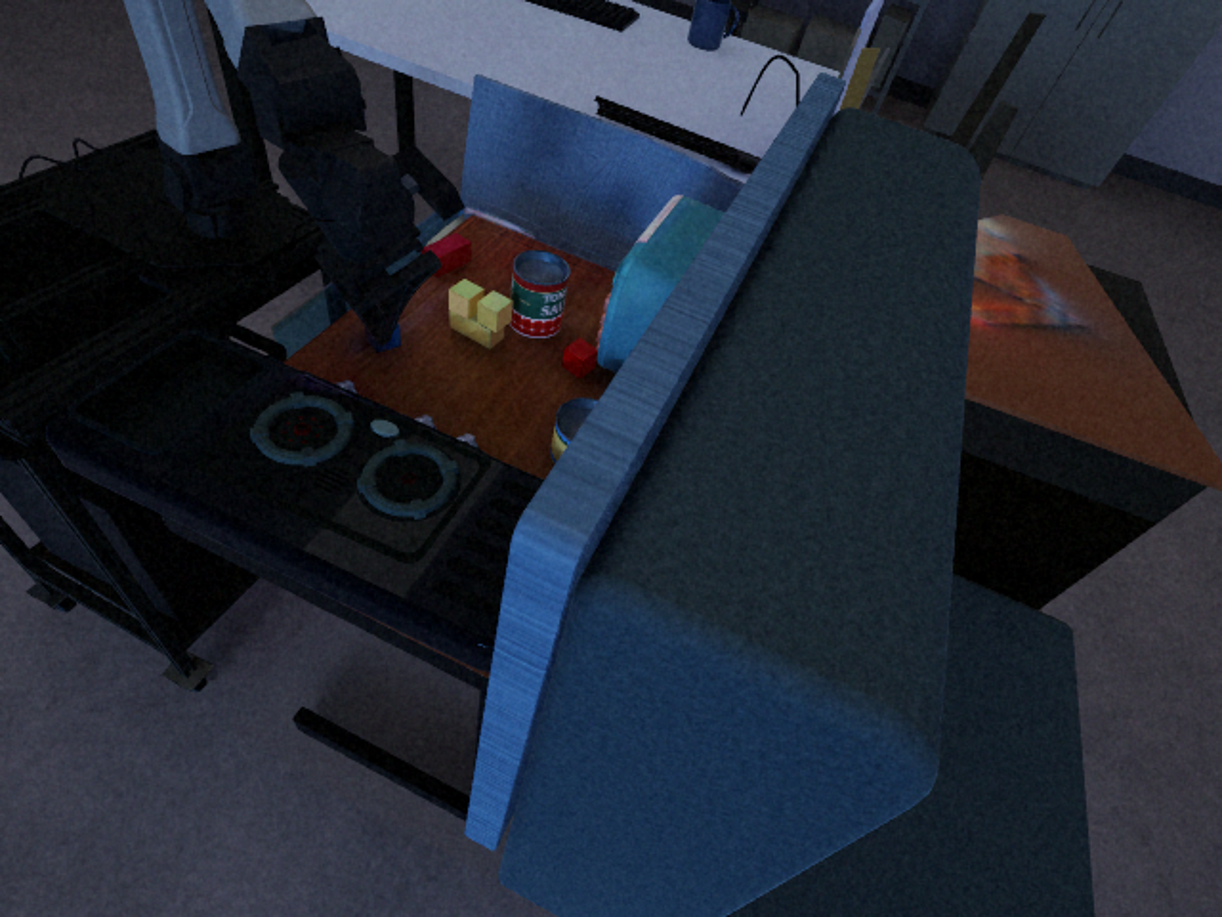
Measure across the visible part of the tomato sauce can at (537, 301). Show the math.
Real span ≈ 10.5 cm
Opposite edges: (533, 338), (544, 250)
Apparent span = sqrt((544 - 533)^2 + (338 - 250)^2) = 89 px
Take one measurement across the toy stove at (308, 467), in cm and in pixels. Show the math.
Real span ≈ 18.4 cm
Opposite edges: (261, 563), (346, 390)
Apparent span = sqrt((346 - 261)^2 + (563 - 390)^2) = 193 px
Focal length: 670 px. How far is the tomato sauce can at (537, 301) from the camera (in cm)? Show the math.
Distance = focal length * real span / apparent span = 670 * 10.5 / 89 = 79.0 cm
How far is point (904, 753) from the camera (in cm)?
25.8
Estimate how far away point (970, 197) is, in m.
0.605
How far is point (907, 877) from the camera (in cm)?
75.1
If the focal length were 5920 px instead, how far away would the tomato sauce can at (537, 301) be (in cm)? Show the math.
Distance = focal length * real span / apparent span = 5920 * 10.5 / 89 = 698.4 cm
